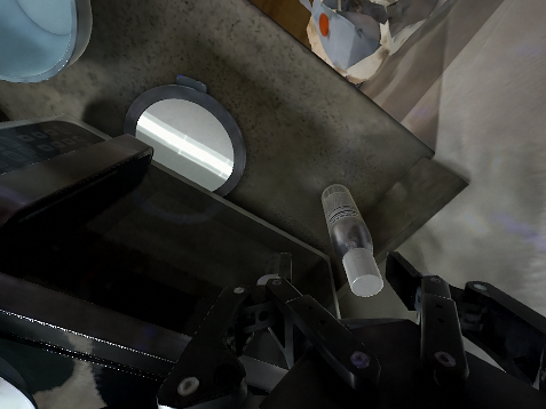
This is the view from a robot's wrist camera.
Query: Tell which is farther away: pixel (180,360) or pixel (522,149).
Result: pixel (522,149)
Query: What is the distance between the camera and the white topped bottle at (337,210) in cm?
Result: 31.7 centimeters
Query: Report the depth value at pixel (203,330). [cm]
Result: 8.6 centimeters
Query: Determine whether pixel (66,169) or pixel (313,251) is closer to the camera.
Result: pixel (66,169)
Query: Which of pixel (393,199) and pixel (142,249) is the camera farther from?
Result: pixel (393,199)
